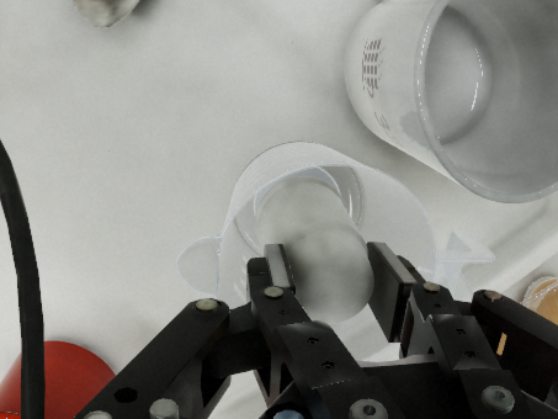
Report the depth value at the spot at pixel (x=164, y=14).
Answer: 20.4 cm
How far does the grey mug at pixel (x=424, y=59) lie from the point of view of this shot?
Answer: 12.9 cm
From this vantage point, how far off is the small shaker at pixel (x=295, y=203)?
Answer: 18.5 cm
